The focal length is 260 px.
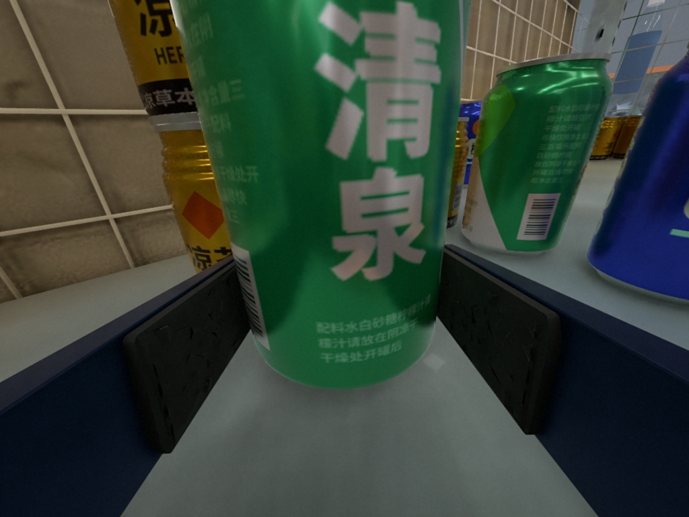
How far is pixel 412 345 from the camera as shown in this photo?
70 mm

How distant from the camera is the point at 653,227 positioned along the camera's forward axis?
0.12 meters

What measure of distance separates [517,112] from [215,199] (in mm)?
168

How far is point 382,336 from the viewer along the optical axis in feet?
0.21

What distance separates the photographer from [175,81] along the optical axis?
0.09m

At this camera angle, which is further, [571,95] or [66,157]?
[66,157]

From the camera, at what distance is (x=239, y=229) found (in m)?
0.06

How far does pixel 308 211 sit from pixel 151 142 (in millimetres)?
216

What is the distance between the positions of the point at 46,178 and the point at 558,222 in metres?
0.33

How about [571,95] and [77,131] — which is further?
[77,131]

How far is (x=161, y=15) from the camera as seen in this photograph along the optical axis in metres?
0.09

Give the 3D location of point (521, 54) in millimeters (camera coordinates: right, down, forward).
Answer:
(339, -391, 494)

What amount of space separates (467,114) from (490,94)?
0.22 meters

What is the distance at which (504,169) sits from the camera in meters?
0.16

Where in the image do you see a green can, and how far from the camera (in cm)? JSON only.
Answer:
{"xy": [341, 134], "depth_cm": 4.4}

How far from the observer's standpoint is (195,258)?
127 millimetres

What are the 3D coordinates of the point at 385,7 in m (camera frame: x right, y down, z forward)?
(0.006, -0.037, 0.038)

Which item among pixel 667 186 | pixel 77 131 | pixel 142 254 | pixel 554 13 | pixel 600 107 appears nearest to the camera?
pixel 667 186
